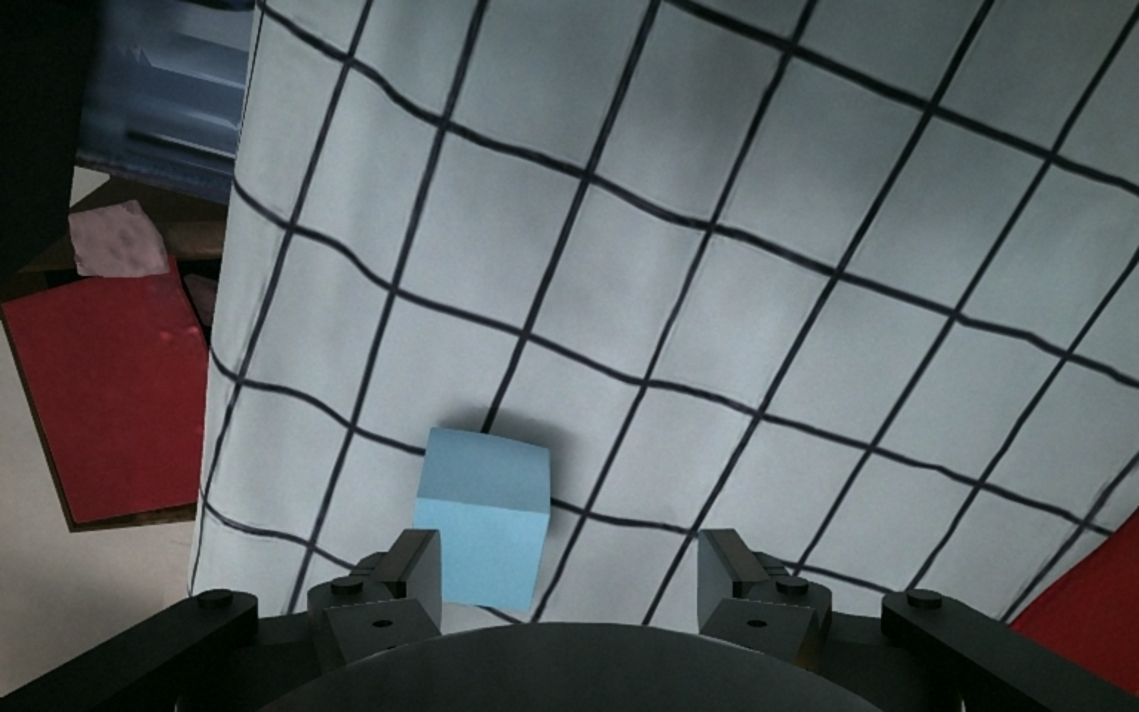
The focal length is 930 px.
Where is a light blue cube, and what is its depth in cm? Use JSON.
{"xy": [482, 562], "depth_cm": 25.5}
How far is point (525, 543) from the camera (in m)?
0.252
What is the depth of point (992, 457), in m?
0.286
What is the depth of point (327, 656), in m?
0.120
